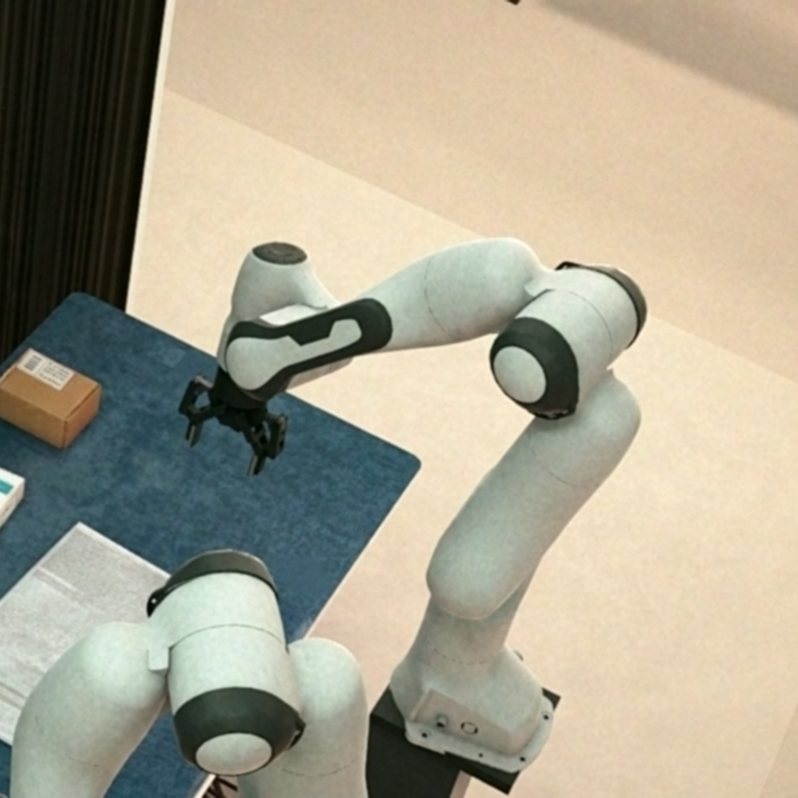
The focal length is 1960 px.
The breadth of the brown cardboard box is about 0.14 metres.
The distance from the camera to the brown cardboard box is 2.79 metres.
